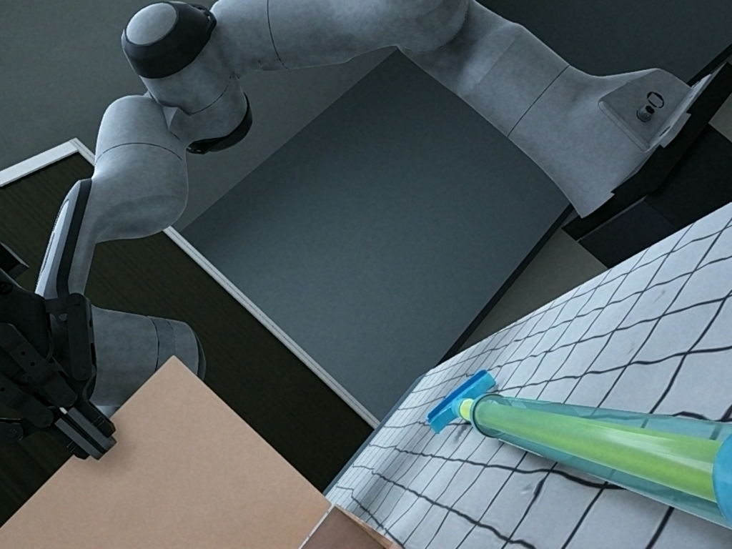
How much distance lies between pixel <117, 407> and pixel <86, 501>, point to point (mm)? Reply in plain English. The distance of pixel <117, 407> from pixel <86, 501> is about 204mm.
Quick one: depth of pixel <254, 465> (mm)? Reply in plain English. The depth at pixel <254, 465> is 403mm.
Can you tell if pixel <540, 127> is more than 1000mm away from the camera? No.
